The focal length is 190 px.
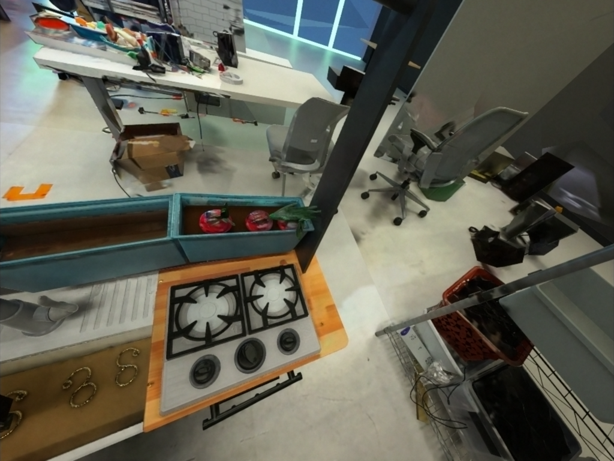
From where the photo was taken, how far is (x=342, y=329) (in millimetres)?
469

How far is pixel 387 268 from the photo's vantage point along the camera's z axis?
4.506 ft

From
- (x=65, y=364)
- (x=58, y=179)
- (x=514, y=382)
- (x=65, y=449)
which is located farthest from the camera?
(x=58, y=179)

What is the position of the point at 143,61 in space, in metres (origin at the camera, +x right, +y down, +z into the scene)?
(-0.796, -0.822, 0.917)

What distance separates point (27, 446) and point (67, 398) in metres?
0.060

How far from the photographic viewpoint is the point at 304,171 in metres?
0.968

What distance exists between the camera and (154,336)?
0.368m

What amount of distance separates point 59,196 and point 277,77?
1562mm

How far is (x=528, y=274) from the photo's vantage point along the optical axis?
0.773 m

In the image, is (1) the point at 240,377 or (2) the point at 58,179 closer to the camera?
(1) the point at 240,377

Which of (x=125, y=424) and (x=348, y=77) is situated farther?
(x=348, y=77)

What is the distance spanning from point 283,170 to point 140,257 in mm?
795

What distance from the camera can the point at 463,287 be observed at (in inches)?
33.43

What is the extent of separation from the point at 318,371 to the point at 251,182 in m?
1.348

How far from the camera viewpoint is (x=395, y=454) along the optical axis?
2.567ft

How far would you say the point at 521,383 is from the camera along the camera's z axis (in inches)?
30.72

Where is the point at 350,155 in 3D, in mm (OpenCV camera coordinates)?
(65, -112, 282)
